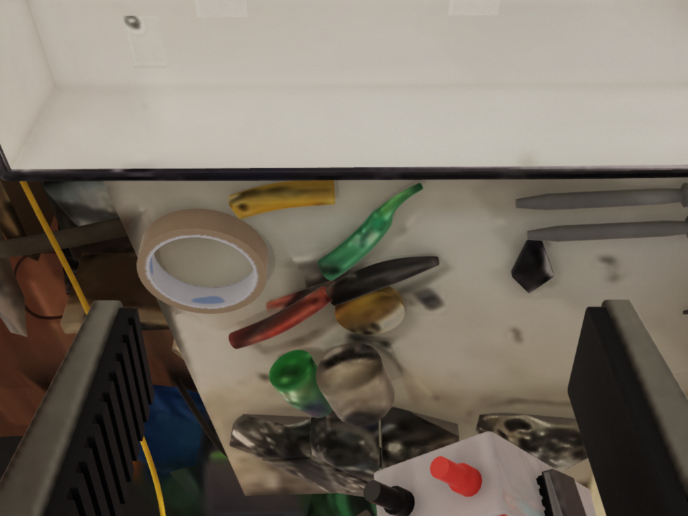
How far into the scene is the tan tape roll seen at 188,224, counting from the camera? 513 millimetres.
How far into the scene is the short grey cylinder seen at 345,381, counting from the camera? 607 millimetres.
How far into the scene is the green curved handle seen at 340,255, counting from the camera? 535 millimetres.
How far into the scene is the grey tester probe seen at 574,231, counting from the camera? 525 millimetres.
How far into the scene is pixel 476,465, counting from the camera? 293 millimetres.
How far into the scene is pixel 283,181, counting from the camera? 502 millimetres.
